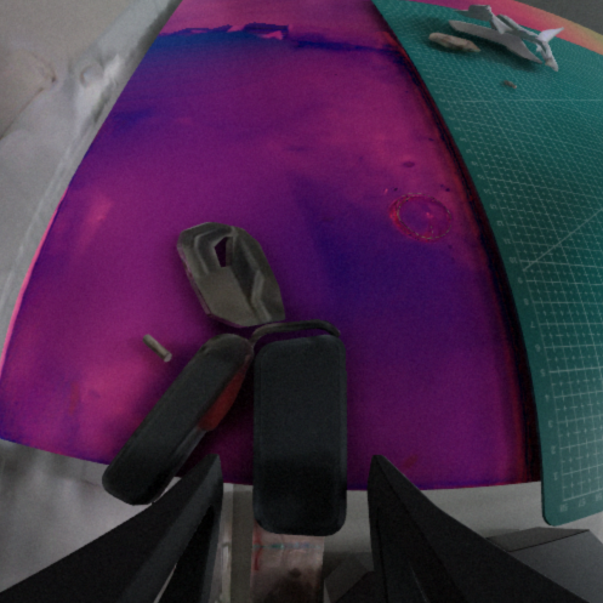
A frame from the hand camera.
Operator: Side offset from my fingertips to the crumpled white tissue? Round it.
Robot: 7in to the right
Operator: Would you say the end effector should go up or down, in its camera view, to point directly at the crumpled white tissue?
Robot: up
Operator: Before approaching the spot at pixel <142, 159>, how far must I move horizontally and vertically to be lined up? Round it.
Robot: 3in to the left, then 3in up
Operator: From the fingertips, how far forward (along the gripper axis) is the crumpled white tissue? Round it.
Robot: about 9in
Operator: gripper-frame offset to the spot at pixel <171, 117>? Round it.
Robot: 3in to the left, then 5in up, then 6in forward
Operator: Move the end effector until it points at the spot at pixel <329, 134> — how far in each direction, sideways and vertical? Round it.
Robot: 1in to the right, then 4in up
Operator: Distance from the jaw tips to the spot at pixel <329, 134> along the approach axis? Round it.
Robot: about 5in
Operator: What's the along-axis gap between the gripper tips and the spot at pixel <142, 159>? Round it.
Robot: about 5in
